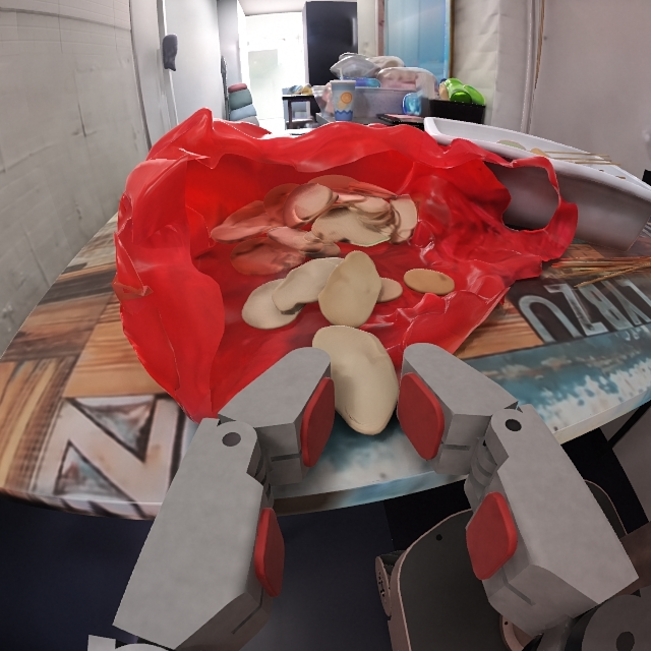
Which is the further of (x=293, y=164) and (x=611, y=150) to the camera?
(x=611, y=150)

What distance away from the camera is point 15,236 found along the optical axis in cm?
90.4

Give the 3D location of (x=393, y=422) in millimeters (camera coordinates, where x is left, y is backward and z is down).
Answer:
(-33, -156, 47)

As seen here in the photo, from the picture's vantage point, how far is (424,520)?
2.308ft

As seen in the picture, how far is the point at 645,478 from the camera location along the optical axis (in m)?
0.60

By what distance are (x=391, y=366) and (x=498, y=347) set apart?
0.08 m

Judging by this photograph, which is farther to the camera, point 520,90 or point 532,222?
point 520,90

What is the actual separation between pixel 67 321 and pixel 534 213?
0.47 metres

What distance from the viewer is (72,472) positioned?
5.06 inches

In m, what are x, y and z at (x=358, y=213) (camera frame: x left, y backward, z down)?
(-0.029, -0.281, -0.098)

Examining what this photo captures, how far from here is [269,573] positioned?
68mm

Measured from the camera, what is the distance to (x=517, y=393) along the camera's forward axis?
0.16 meters

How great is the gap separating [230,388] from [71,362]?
0.13 meters

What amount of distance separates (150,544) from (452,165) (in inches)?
13.19

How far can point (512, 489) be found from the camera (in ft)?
0.24

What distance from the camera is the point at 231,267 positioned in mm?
269

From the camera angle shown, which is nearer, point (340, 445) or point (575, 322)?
point (340, 445)
